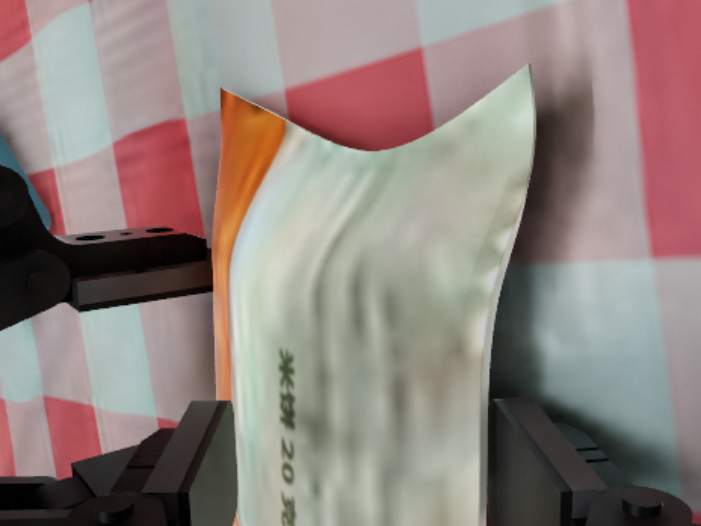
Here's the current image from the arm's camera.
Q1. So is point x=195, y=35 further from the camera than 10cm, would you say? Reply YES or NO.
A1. YES

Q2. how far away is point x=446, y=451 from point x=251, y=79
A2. 9.7cm

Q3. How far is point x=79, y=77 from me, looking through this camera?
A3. 25.4cm

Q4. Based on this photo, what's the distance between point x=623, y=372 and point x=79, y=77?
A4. 18.4cm

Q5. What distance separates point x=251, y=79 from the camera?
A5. 19.5cm

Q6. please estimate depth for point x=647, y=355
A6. 13.5cm

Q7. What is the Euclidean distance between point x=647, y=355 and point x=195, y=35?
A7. 13.1cm

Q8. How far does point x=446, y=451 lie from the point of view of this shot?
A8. 14.5cm

